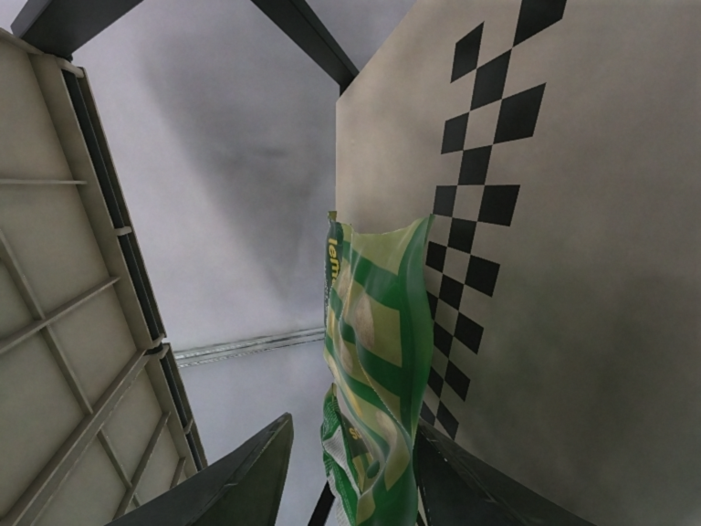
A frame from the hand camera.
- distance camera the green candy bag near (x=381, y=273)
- 0.08 metres
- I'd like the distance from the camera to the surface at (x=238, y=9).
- 0.20 metres
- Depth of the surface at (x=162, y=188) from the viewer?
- 0.29 metres
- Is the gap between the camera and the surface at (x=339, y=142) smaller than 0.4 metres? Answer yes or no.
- Yes
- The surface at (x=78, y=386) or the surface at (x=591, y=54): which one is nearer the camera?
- The surface at (x=591, y=54)
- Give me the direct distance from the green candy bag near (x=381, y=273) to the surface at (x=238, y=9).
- 0.29 metres
